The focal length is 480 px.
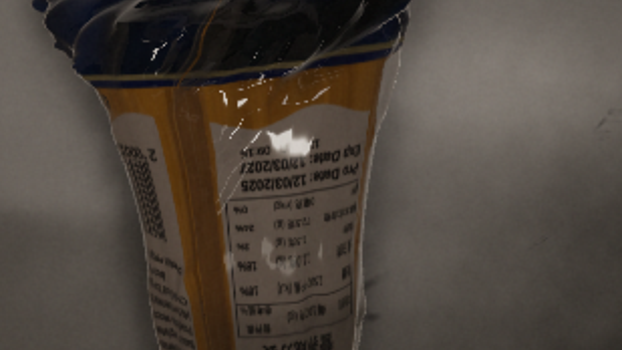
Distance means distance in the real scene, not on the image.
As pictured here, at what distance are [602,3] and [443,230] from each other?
0.231 feet

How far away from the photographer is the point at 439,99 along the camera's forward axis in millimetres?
132

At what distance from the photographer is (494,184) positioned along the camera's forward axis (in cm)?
14.1

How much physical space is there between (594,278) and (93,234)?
0.154 meters

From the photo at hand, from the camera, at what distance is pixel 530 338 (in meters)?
0.157

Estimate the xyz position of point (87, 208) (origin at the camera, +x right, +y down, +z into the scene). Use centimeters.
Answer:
(-6.5, 1.0, 13.4)

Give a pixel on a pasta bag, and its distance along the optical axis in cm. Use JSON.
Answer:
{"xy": [258, 332], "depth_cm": 10.5}

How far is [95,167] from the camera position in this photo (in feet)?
0.428

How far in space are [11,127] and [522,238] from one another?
150mm

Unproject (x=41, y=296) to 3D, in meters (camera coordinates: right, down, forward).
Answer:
(-0.084, 0.038, 0.141)

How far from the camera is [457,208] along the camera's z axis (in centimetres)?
14.2

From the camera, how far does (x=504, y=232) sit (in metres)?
0.145

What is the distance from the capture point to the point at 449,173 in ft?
0.455

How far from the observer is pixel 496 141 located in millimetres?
137
